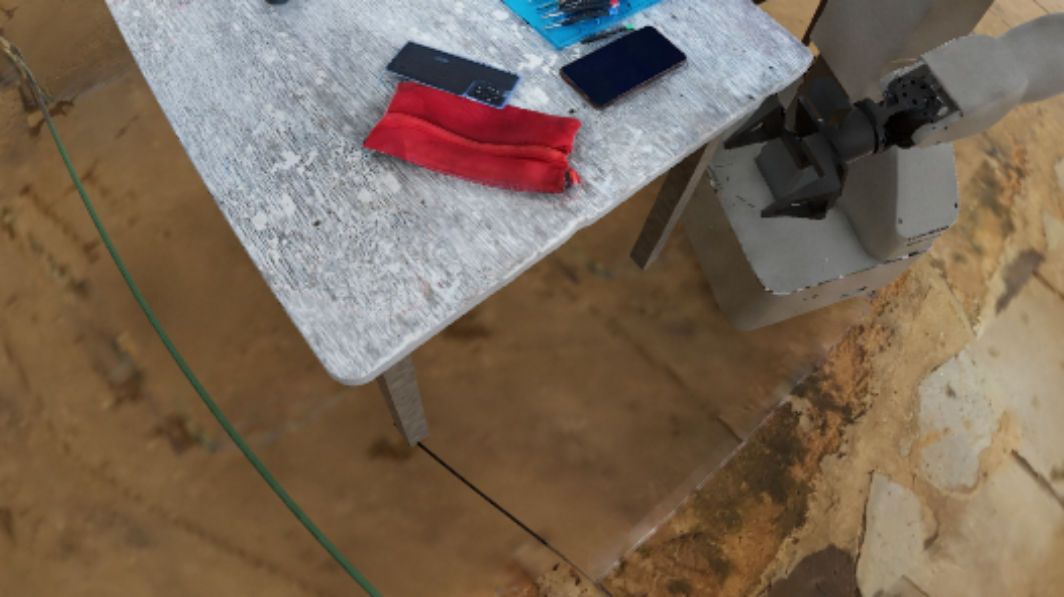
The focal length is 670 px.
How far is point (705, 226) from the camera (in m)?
1.384
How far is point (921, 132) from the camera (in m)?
0.652
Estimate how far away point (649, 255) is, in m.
1.438
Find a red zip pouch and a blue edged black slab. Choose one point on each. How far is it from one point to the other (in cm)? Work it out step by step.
Red zip pouch: pixel (420, 136), depth ≈ 74.0 cm
Blue edged black slab: pixel (453, 75), depth ≈ 80.3 cm
Difference in the image plane ≈ 9.3 cm
Depth difference = 80.3 - 74.0 = 6.3 cm
Distance = sqrt(difference in the image plane^2 + depth difference^2) = sqrt(9.3^2 + 6.3^2) = 11.2 cm
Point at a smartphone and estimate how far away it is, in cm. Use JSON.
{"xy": [643, 51], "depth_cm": 85.6}
